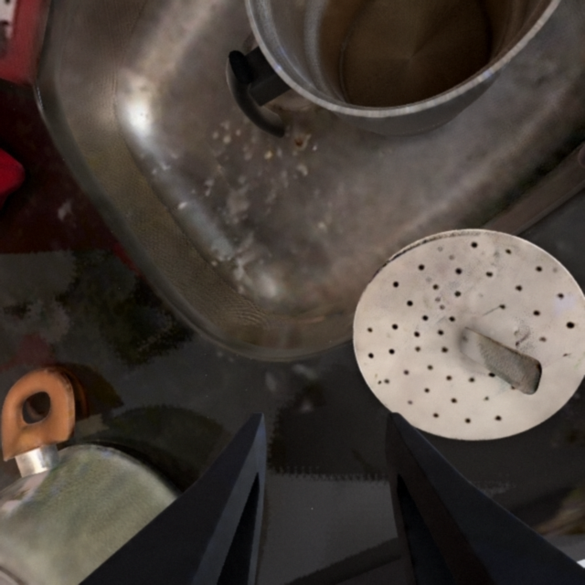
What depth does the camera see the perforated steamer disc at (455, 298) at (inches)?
8.1 inches
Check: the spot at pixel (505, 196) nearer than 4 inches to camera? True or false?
false
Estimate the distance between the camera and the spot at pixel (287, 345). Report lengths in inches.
10.6 inches
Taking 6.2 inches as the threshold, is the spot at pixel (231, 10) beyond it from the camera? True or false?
true
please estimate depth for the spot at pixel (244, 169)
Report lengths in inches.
13.4 inches
